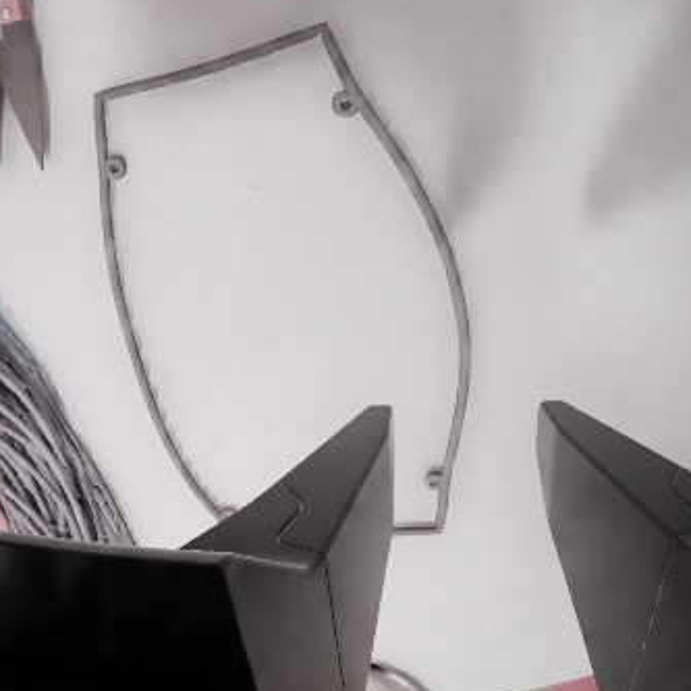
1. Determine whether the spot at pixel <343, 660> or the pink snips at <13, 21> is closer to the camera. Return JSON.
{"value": "spot at pixel <343, 660>"}
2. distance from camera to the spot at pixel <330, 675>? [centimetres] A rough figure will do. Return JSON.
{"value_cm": 6}
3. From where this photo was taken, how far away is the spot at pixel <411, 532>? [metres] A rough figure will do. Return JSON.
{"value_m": 0.17}
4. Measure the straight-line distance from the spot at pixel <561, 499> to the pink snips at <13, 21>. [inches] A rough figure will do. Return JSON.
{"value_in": 6}
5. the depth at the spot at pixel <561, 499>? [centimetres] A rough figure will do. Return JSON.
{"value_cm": 9}
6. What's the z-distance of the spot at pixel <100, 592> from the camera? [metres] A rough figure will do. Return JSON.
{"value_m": 0.04}
